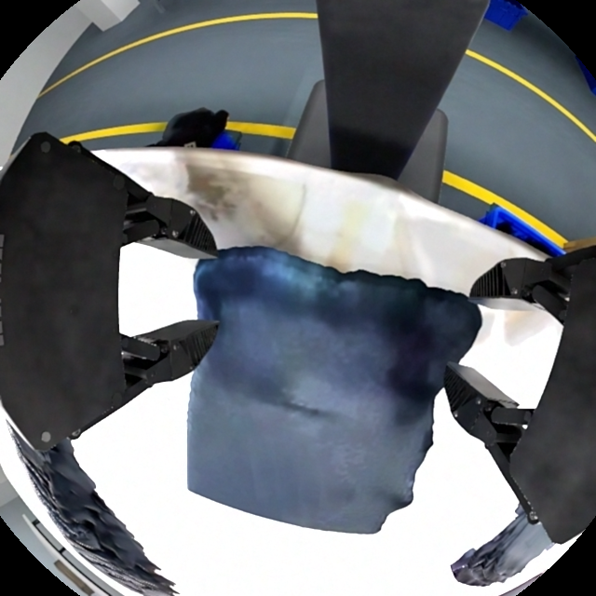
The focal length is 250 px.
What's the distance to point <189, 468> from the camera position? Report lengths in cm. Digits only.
21.9
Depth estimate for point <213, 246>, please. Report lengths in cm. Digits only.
16.5
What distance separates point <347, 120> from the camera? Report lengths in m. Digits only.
0.360
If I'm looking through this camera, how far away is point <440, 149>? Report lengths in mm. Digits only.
585
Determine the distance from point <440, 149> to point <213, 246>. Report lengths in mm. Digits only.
757
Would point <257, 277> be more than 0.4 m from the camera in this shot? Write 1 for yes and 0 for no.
0
